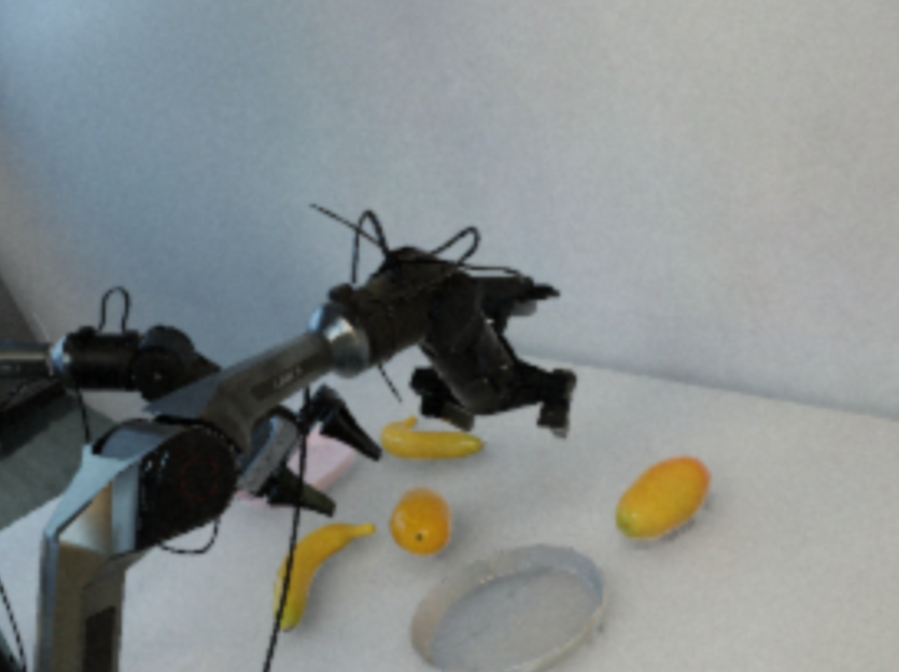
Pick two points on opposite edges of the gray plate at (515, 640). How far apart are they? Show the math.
Actual size: about 18.1 cm
Edge pixels: (422, 660), (602, 570)
Size in pixels = sqrt((602 - 422)^2 + (660 - 570)^2) = 201 px
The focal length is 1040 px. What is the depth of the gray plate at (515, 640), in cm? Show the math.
Distance from the camera = focal length * actual size / size in pixels = 1040 * 18.1 / 201 = 93.7 cm
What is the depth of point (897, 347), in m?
0.937
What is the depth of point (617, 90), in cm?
105.1
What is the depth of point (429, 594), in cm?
100.8
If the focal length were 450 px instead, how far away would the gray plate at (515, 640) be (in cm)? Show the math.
Distance from the camera = focal length * actual size / size in pixels = 450 * 18.1 / 201 = 40.5 cm
